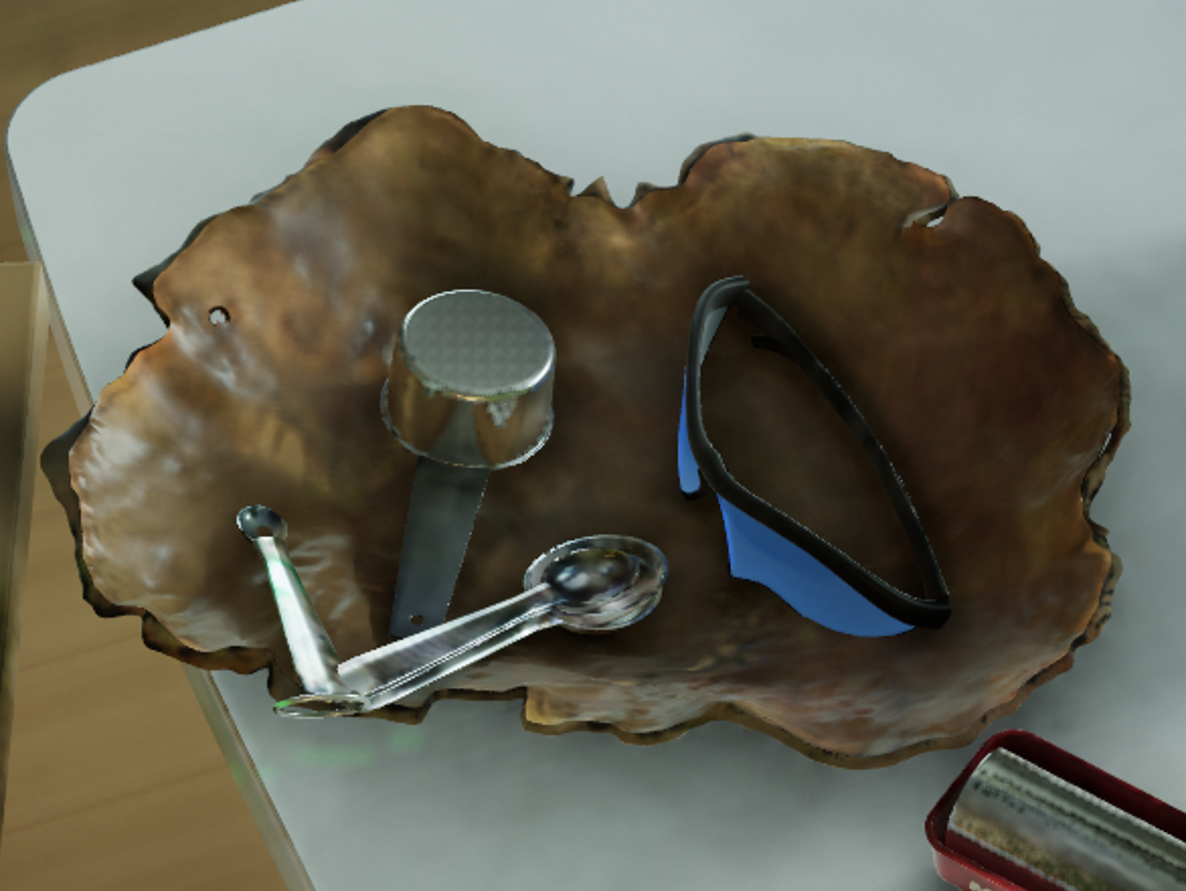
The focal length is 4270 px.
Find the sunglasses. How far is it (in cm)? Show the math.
Pixel: (784, 545)
Opposite edges: (692, 315), (877, 635)
Apparent size = sqrt((877 - 692)^2 + (635 - 315)^2) = 370 px
True size ≈ 11.4 cm
Depth = focal length * true size / apparent size = 4270 * 11.4 / 370 = 131.6 cm
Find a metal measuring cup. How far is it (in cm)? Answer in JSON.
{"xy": [438, 406], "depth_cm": 126.5}
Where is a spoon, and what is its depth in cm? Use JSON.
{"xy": [600, 596], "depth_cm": 126.0}
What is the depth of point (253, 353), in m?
1.296
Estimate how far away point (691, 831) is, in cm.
123.6
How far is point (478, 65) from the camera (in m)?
1.420
